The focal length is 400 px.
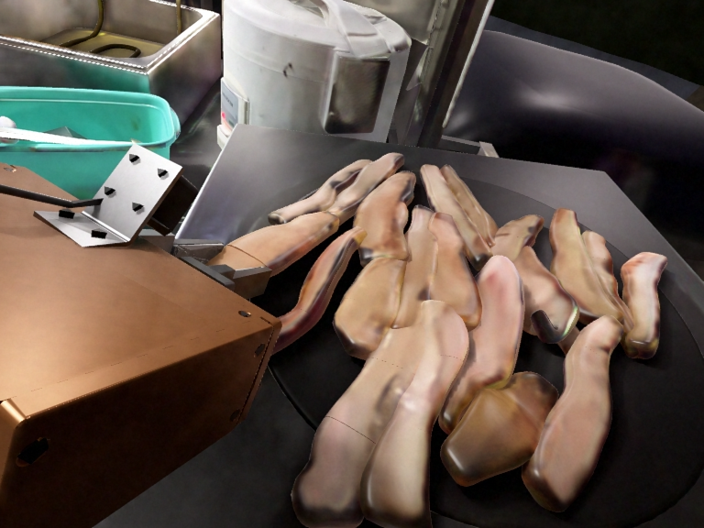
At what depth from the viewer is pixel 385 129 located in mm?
538

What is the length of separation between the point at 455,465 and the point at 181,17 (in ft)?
2.801

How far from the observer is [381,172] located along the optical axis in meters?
0.368

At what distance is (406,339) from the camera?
229 mm

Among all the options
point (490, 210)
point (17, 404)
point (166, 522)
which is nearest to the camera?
point (17, 404)

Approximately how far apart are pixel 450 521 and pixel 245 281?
14.9 cm

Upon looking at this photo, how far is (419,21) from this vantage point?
565 millimetres

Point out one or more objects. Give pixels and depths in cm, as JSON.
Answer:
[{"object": "meat strip", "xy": [509, 306], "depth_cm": 24.2}]

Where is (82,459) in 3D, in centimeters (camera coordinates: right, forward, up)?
(-5.5, 8.3, -4.0)

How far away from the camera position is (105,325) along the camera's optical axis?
9.9 cm

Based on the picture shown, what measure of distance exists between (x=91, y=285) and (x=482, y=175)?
0.389 m

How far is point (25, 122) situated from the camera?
462mm

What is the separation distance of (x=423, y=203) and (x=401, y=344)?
174 mm

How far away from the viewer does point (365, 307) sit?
0.244 metres

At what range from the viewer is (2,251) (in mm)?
112

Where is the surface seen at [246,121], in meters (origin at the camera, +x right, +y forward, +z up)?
(-0.127, 0.481, 0.170)

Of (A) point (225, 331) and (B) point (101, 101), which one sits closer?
(A) point (225, 331)

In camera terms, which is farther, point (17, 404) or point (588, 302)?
point (588, 302)
